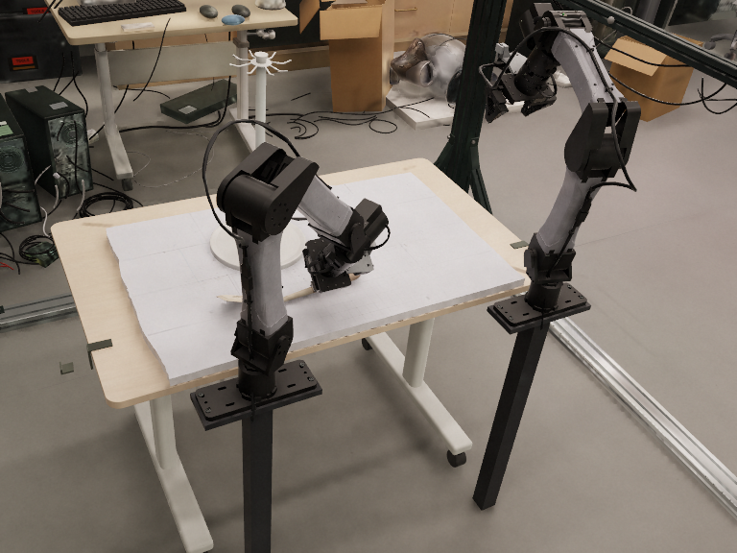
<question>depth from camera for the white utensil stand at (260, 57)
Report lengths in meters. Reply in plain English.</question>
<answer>It's 1.37 metres away.</answer>
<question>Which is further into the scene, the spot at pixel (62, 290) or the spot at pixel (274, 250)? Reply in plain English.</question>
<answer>The spot at pixel (62, 290) is deeper.</answer>
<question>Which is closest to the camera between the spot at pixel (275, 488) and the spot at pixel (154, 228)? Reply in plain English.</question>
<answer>The spot at pixel (154, 228) is nearer the lens.</answer>
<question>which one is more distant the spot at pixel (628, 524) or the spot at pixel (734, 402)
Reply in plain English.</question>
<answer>That's the spot at pixel (734, 402).</answer>
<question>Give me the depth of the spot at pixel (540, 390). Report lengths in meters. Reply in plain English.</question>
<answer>Its depth is about 2.28 metres.</answer>
